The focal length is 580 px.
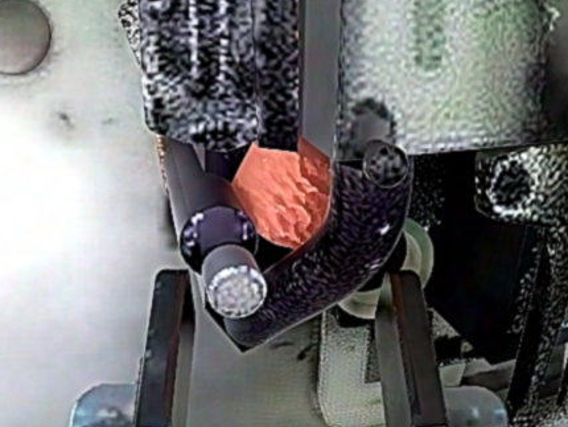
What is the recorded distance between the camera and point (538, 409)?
5.35 inches

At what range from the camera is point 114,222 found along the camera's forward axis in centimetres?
20.4

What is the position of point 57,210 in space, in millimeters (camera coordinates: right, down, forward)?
(-81, 1, 197)

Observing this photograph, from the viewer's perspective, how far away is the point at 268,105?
112mm

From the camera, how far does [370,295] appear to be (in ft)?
0.579

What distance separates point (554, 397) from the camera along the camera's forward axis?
136mm

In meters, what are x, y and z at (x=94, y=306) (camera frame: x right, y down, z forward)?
(-0.072, 0.037, 0.213)

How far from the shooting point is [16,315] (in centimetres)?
20.7

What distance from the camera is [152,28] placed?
0.336 feet

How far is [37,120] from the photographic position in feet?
0.607

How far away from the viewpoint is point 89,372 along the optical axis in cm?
22.2

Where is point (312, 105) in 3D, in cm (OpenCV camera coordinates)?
(0.5, -2.1, 10.9)
